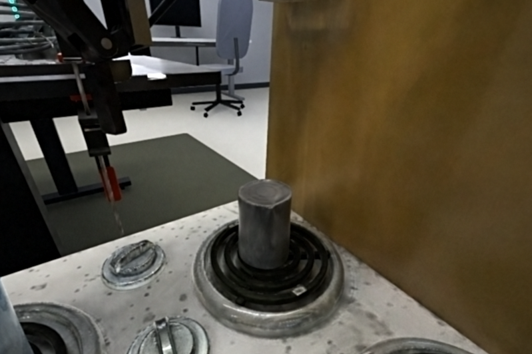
**Question:** The dark grey cylinder: how wide in metres? Roughly is fine. Digits only.
**Answer:** 0.04

**Question:** How long is the dark grey cylinder please in metres? Roughly is fine. Digits only.
**Answer:** 0.07

